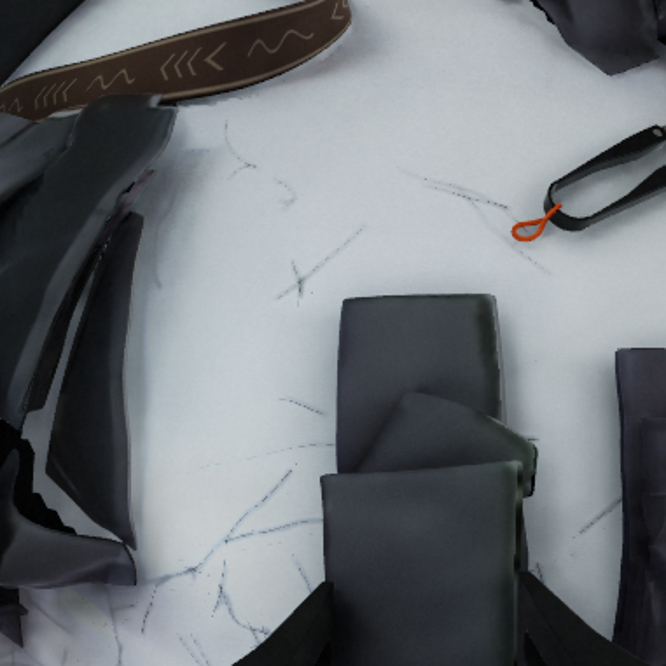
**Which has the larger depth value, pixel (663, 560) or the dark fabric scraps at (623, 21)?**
the dark fabric scraps at (623, 21)

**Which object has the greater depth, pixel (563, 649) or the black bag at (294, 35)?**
the black bag at (294, 35)

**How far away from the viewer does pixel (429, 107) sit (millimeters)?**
166 mm

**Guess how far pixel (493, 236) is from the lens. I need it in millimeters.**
142 mm

